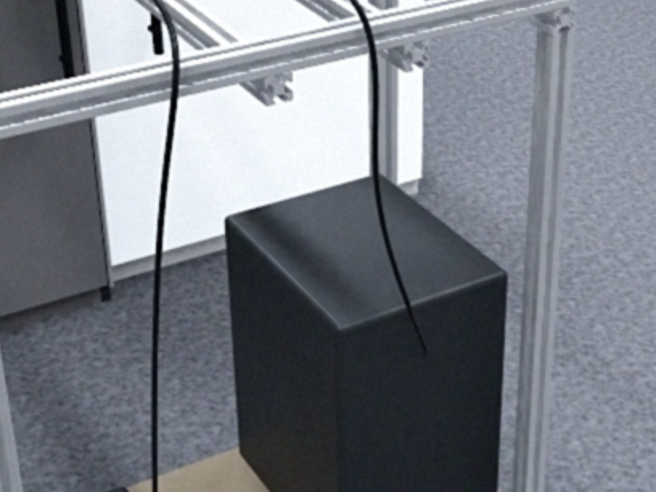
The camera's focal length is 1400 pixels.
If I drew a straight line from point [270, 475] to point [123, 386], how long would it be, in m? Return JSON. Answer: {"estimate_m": 0.37}
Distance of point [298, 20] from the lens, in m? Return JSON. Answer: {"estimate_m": 1.73}
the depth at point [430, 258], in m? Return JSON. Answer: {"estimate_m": 1.15}
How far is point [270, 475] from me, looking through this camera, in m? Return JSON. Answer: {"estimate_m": 1.28}
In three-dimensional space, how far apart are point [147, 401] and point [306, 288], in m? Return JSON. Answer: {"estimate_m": 0.51}
